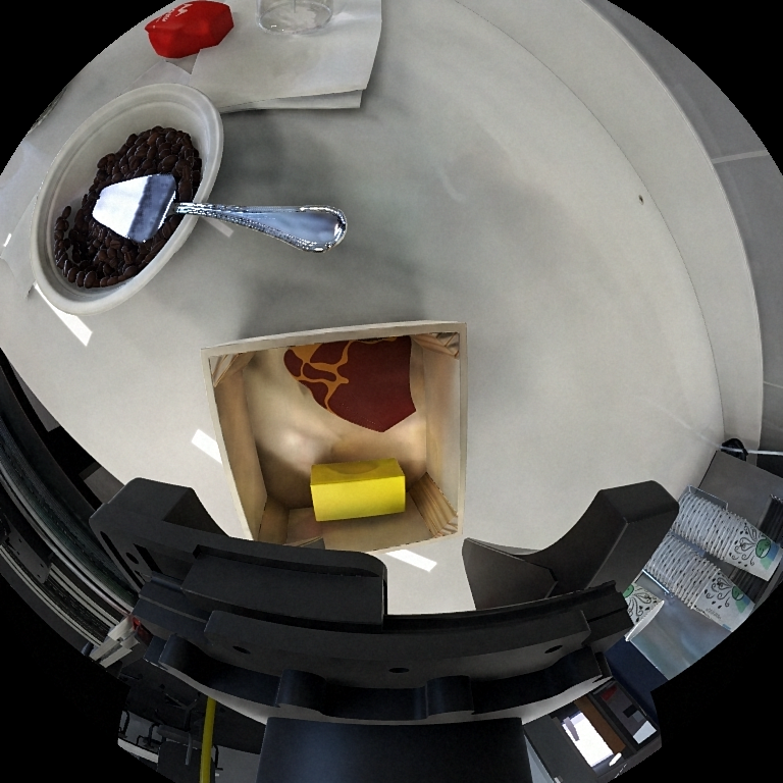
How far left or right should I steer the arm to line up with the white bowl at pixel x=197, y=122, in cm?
Left: 12 centimeters.
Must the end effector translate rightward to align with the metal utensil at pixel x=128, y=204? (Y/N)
N.
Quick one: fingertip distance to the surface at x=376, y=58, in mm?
362 millimeters.
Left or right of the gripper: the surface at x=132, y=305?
Left.
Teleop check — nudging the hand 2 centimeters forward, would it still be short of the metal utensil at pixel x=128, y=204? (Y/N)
Y.
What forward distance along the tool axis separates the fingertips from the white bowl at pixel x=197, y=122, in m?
0.05 meters.
